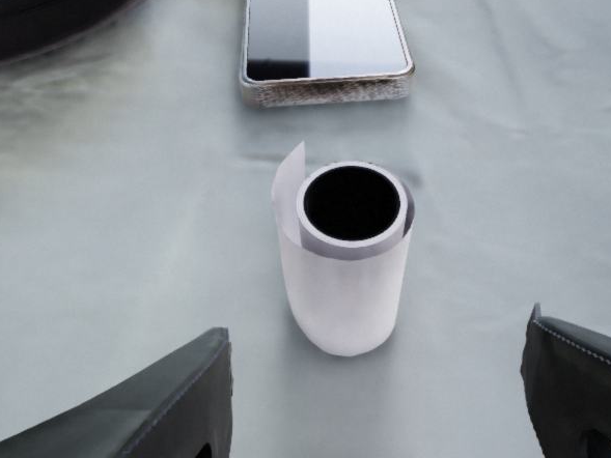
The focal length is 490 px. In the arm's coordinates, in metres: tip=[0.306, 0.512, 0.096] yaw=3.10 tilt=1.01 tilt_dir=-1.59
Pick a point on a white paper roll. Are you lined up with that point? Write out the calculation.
White paper roll: at (369, 210)
Going straight down, the gripper lands at: (364, 447)
Offset right in the image ≈ 0.003 m
Offset up in the image ≈ 0.055 m
Image right, in the arm's axes = (cos(yaw), sin(yaw)) = (cos(3.10), sin(3.10)) = (-0.999, 0.042)
Image up, in the arm's axes = (-sin(yaw), cos(yaw)) = (-0.042, -0.999)
Move = offset right × image right + offset up × image up = 0.003 × (-0.999, 0.042) + 0.055 × (-0.042, -0.999) = (-0.005, -0.055) m
New position = tip + move = (0.306, 0.512) + (-0.005, -0.055) = (0.301, 0.457) m
Distance to move = √((-0.005)² + (-0.055)²) = 0.055 m
Lined up (within 0.02 m)? 0.055 ≥ 0.02, so no
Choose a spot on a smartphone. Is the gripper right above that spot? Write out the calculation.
Smartphone: at (296, 10)
Going straight down, the gripper lands at: (364, 447)
Offset right in the image ≈ -0.027 m
Offset up in the image ≈ 0.208 m
Image right, in the arm's axes = (cos(yaw), sin(yaw)) = (cos(3.10), sin(3.10)) = (-0.999, 0.042)
Image up, in the arm's axes = (-sin(yaw), cos(yaw)) = (-0.042, -0.999)
Move = offset right × image right + offset up × image up = -0.027 × (-0.999, 0.042) + 0.208 × (-0.042, -0.999) = (0.018, -0.209) m
New position = tip + move = (0.306, 0.512) + (0.018, -0.209) = (0.324, 0.303) m
Distance to move = √(0.018² + (-0.209)²) = 0.210 m
Lined up (within 0.02 m)? 0.210 ≥ 0.02, so no
